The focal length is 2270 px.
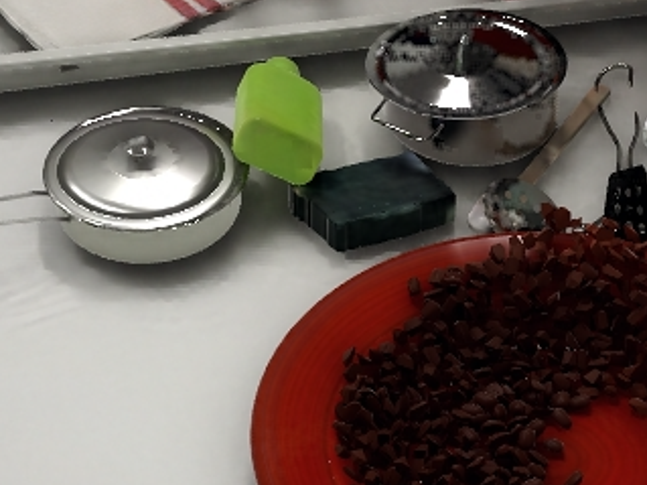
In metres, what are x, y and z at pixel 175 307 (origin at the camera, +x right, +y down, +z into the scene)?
(-0.070, 0.031, 1.068)

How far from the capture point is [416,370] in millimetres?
1020

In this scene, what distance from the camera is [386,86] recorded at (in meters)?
1.137

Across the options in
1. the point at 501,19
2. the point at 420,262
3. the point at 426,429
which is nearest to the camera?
the point at 426,429

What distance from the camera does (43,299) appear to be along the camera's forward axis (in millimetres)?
1074

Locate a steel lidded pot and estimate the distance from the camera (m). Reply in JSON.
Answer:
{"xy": [493, 132], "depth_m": 1.133}

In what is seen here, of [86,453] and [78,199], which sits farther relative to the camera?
[78,199]

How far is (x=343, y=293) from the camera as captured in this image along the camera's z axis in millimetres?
1038

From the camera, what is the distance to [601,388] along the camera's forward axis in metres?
1.019

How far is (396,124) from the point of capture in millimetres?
1157

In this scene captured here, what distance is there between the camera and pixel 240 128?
1093mm

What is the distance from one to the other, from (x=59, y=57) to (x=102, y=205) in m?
0.128

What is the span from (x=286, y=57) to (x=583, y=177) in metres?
0.185

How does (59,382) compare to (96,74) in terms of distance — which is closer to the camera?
(59,382)

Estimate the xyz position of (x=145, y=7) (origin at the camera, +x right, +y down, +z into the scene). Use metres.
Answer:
(-0.097, -0.128, 1.233)

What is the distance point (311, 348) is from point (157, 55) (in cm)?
24.8

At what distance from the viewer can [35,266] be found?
1.092 metres

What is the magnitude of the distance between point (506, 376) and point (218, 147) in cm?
19.7
